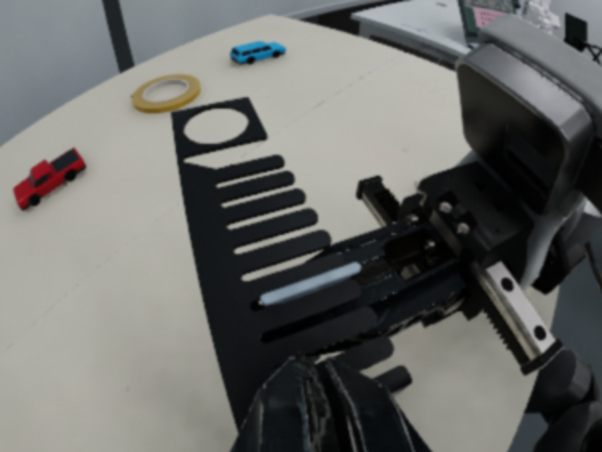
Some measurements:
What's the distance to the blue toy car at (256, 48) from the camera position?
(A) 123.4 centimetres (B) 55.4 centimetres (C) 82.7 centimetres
B
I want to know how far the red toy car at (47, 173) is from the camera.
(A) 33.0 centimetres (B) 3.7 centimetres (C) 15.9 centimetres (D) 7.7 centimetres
A
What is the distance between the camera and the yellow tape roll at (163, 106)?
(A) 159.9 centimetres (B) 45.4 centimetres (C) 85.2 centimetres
B
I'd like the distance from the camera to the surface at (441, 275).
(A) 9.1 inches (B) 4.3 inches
B
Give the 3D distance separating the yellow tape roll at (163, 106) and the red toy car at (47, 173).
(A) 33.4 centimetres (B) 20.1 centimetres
B
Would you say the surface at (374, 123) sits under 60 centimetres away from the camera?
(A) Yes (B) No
A
